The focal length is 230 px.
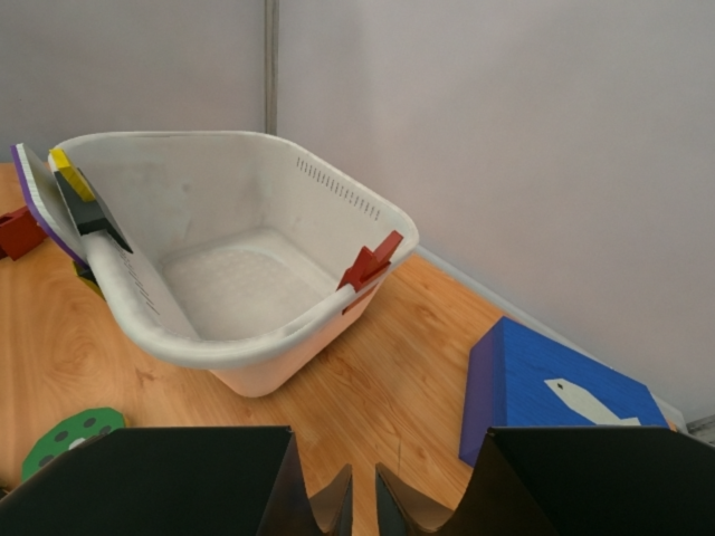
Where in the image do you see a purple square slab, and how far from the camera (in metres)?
(57, 228), 0.130 metres

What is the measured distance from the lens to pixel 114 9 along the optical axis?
48.1cm

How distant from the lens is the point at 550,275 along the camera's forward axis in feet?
1.407

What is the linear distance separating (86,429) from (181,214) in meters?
0.269

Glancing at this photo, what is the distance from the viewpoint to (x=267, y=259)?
41.3cm

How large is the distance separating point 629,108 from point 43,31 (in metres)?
0.991

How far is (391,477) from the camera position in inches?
3.19

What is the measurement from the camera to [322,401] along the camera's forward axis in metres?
0.260

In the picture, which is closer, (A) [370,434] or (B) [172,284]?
(A) [370,434]

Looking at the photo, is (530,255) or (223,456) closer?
(223,456)

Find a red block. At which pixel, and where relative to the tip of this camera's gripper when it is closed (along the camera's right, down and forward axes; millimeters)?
(369,260), offset (5, -93, 55)

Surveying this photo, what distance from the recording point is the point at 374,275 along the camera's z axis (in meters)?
0.185

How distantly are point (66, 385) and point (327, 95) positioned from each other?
0.732 metres

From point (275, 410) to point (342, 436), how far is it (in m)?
0.074

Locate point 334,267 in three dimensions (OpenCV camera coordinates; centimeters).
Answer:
(-4.0, -0.1, 40.4)

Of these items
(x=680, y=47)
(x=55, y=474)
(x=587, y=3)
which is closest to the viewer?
(x=55, y=474)

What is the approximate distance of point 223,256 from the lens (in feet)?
1.294

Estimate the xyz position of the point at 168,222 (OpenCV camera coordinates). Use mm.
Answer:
(-276, -66, 340)

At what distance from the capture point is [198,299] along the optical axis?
319 millimetres
